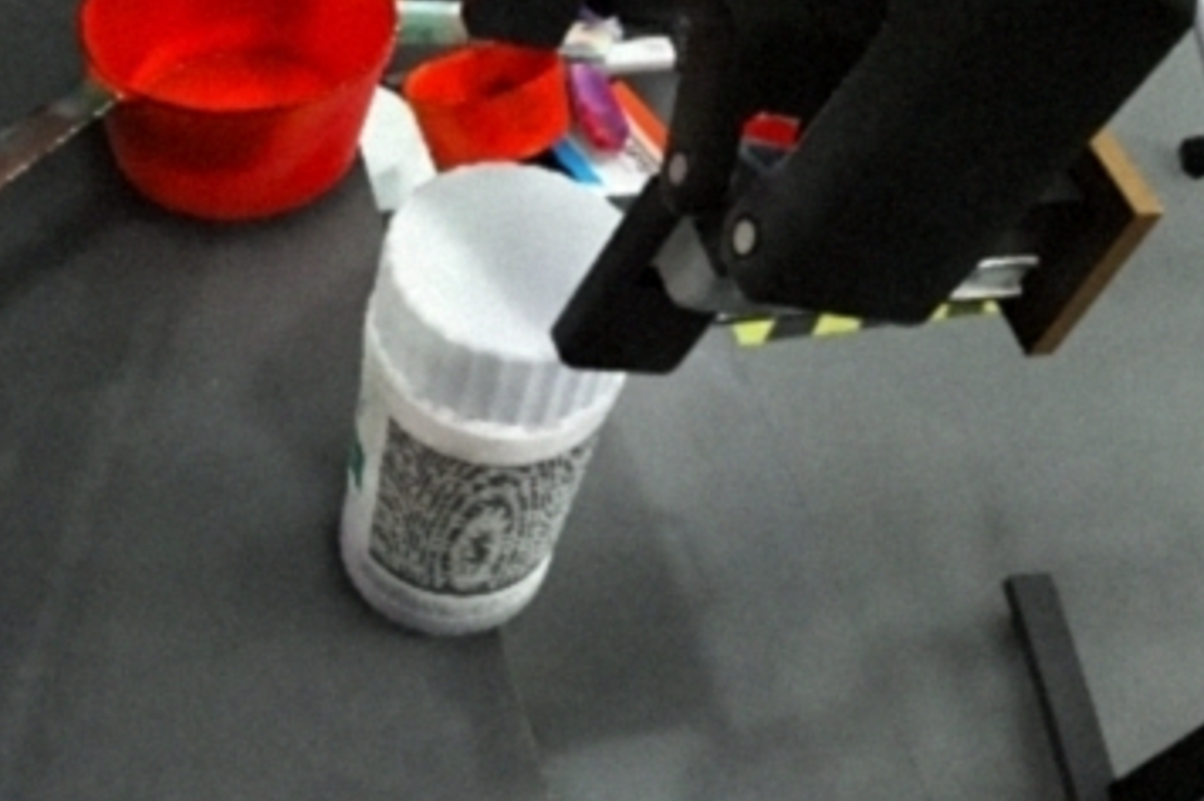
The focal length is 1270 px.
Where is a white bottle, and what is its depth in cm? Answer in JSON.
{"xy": [427, 562], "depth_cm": 27.6}
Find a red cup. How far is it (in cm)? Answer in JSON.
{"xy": [275, 99], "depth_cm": 38.8}
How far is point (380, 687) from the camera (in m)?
0.30
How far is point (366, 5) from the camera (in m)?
0.37
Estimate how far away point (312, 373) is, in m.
0.34
